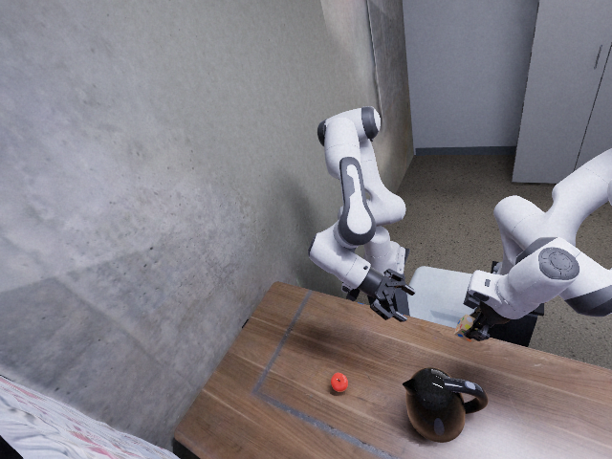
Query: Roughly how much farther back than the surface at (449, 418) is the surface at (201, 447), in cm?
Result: Roughly 26.4 cm farther from the camera.
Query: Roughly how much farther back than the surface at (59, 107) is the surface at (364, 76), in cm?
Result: Roughly 144.0 cm farther from the camera.
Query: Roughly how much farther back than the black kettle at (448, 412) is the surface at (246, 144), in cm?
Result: Roughly 49.5 cm farther from the camera.
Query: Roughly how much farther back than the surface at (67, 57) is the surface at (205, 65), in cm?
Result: Roughly 32.7 cm farther from the camera.
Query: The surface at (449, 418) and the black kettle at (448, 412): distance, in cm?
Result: About 2.4 cm.
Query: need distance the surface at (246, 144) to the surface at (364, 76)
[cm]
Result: About 133.4 cm.
